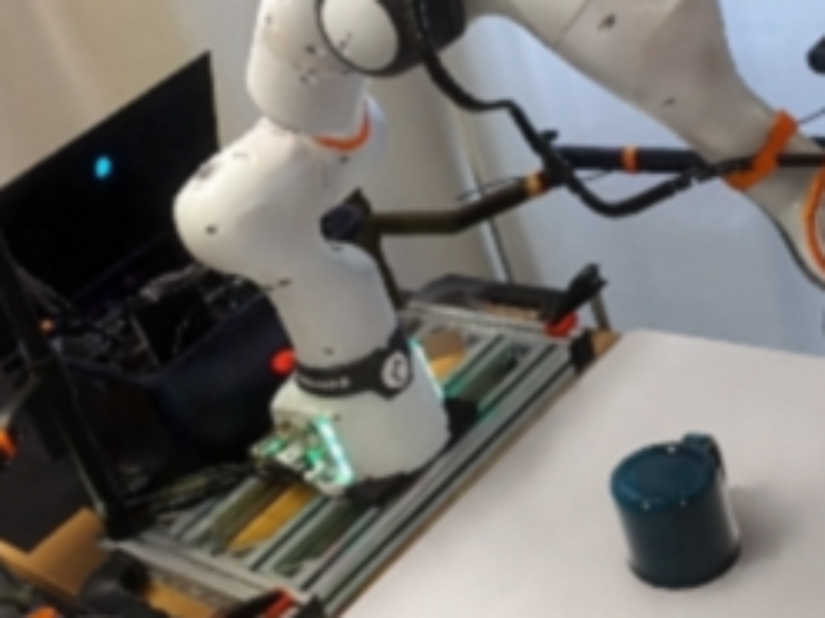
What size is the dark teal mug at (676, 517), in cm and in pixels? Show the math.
Real size ≈ 12.9 cm
Edge pixels: (658, 444), (694, 587)
Apparent size = √((694 - 658)² + (587 - 444)²) = 147 px
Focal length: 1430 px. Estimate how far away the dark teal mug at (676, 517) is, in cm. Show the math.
Depth = focal length × real size / apparent size = 1430 × 12.9 / 147 = 125.5 cm
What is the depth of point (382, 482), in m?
1.481
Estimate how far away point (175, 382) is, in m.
1.559
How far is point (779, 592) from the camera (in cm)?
122.7
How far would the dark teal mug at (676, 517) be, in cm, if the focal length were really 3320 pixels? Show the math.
Depth = focal length × real size / apparent size = 3320 × 12.9 / 147 = 291.3 cm
